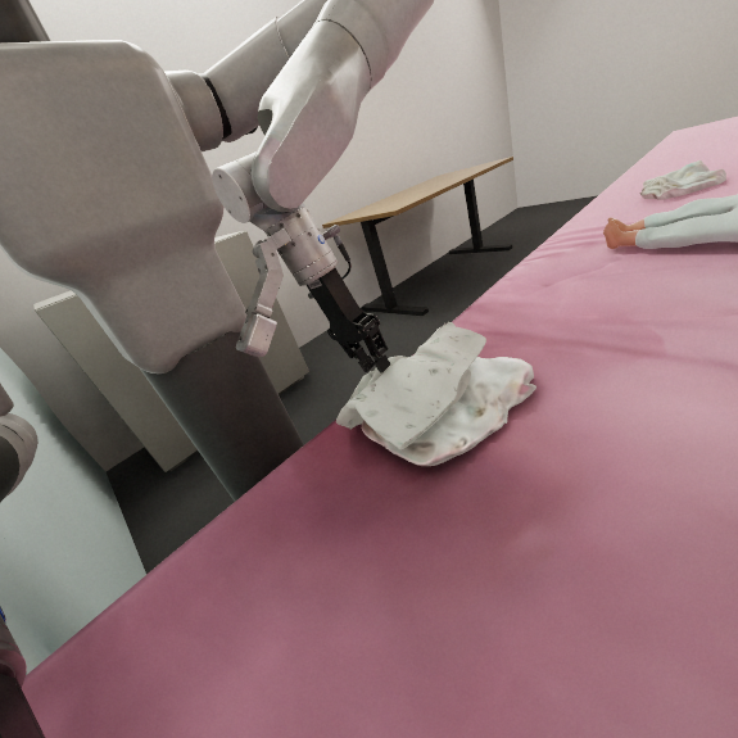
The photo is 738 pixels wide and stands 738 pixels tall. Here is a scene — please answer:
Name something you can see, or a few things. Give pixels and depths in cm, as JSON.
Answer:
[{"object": "pale printed baby garment", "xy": [395, 392], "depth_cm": 44.2}]

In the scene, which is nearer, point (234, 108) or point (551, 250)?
point (234, 108)

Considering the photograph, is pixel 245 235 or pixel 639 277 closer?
pixel 639 277

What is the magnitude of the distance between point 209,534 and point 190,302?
31.1 cm

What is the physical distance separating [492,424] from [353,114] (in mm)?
383

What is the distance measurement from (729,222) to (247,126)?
81.4 cm

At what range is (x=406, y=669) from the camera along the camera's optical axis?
246mm

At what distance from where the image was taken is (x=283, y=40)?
1.524 feet

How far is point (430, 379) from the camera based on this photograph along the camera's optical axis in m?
0.45

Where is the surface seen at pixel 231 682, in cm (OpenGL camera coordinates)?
(-10.1, -23.2, -27.1)

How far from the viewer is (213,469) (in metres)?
0.65

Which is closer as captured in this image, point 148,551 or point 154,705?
point 154,705

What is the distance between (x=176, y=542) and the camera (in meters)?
1.38

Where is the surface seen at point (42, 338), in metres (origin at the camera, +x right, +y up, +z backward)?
(-1.542, 0.148, -1.706)

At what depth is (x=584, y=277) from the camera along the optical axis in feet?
2.24

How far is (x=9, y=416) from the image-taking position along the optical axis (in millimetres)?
449

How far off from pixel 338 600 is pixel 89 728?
0.20 m

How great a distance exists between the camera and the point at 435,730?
0.22 meters
